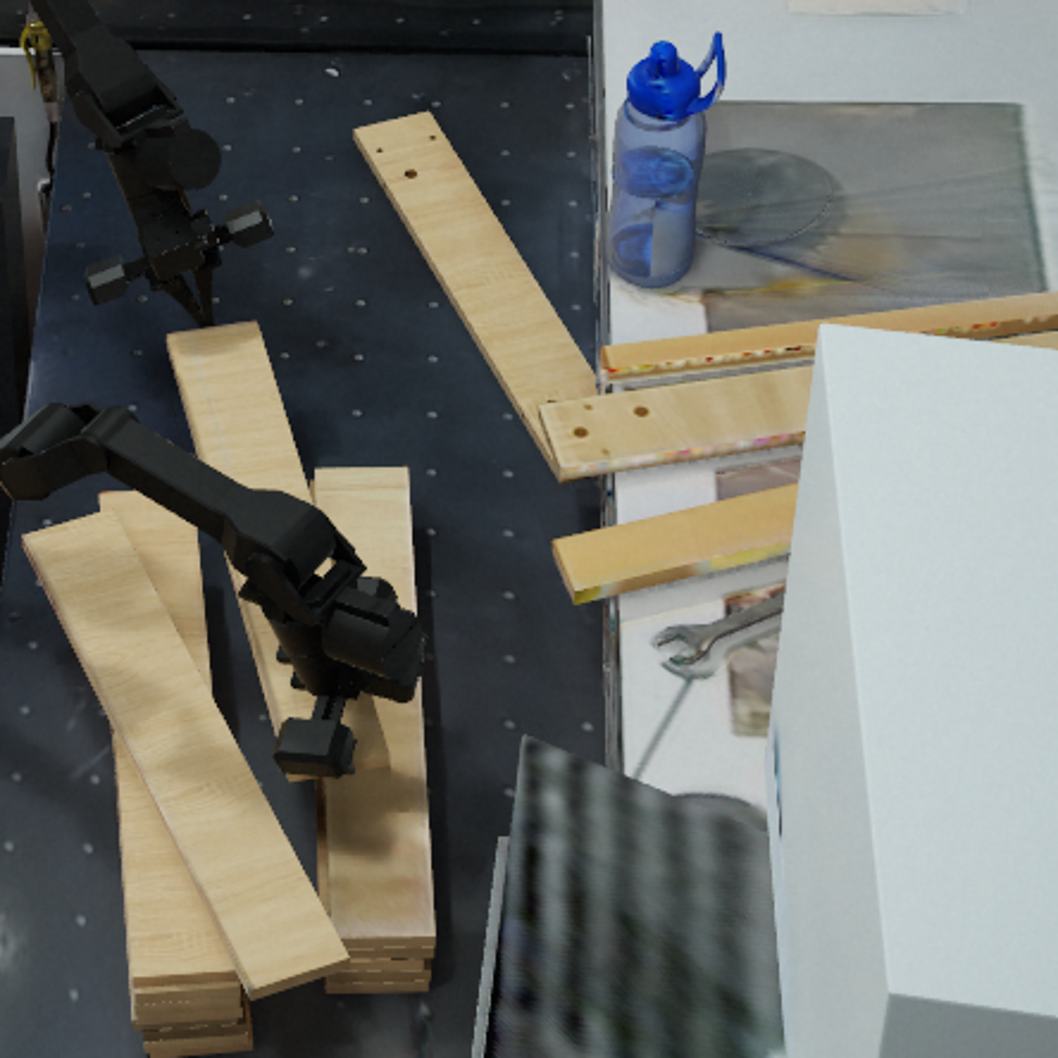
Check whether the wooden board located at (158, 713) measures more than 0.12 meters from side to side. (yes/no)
no
